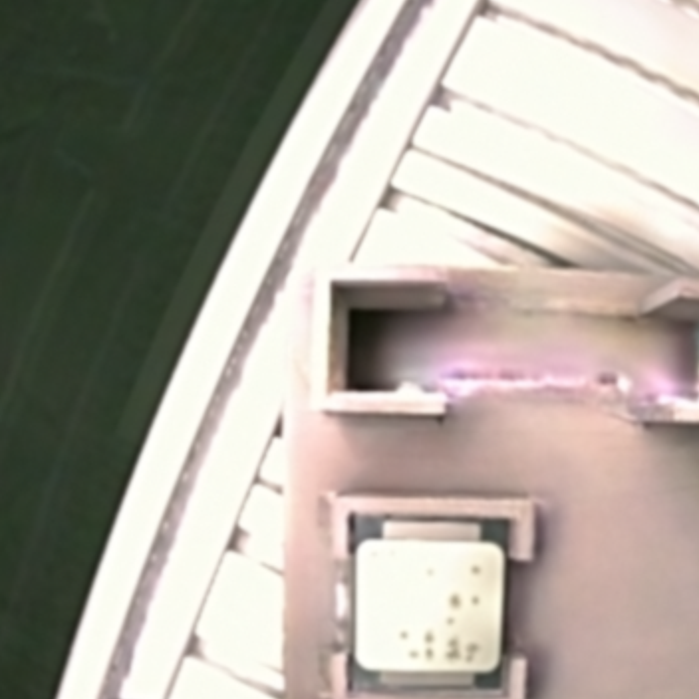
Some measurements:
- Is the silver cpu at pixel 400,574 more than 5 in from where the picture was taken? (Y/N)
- Y
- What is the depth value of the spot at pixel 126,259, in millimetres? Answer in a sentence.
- The range from the camera to the spot at pixel 126,259 is 1122 mm.
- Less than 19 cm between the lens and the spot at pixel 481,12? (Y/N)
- N
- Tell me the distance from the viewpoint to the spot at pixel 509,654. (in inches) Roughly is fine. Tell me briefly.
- The spot at pixel 509,654 sits 8 in from the camera.
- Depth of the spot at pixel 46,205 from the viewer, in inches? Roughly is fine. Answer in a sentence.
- The spot at pixel 46,205 lies at roughly 45 in from the camera.
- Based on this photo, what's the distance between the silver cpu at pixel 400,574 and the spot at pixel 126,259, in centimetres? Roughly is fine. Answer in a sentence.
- The distance from the silver cpu at pixel 400,574 to the spot at pixel 126,259 is 101 cm.
